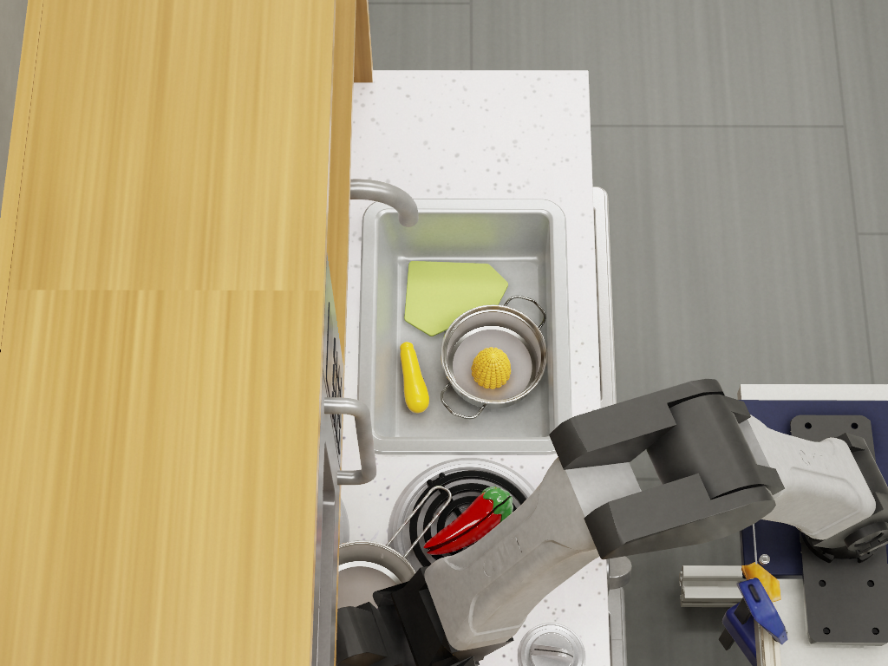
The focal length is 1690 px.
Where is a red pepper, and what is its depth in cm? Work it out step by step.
Position in the image: (494, 497)
Edge pixels: (433, 554), (509, 492)
Size in pixels = √((509 - 433)² + (554 - 492)²) = 98 px
True size ≈ 8.2 cm
Depth = focal length · true size / size in pixels = 1690 · 8.2 / 98 = 141.4 cm
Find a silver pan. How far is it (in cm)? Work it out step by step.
Position in the image: (470, 331)
Edge pixels: (440, 357), (547, 357)
Size in pixels = 547 - 440 = 107 px
True size ≈ 9.7 cm
Depth = focal length · true size / size in pixels = 1690 · 9.7 / 107 = 153.2 cm
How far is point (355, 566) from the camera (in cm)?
142.9
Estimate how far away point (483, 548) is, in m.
1.16
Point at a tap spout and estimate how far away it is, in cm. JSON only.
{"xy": [378, 188], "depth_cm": 138.3}
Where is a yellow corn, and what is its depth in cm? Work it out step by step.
Position in the image: (491, 376)
Edge pixels: (471, 368), (510, 368)
Size in pixels = 510 - 471 = 39 px
True size ≈ 3.7 cm
Depth = focal length · true size / size in pixels = 1690 · 3.7 / 39 = 160.3 cm
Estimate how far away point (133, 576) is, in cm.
93.9
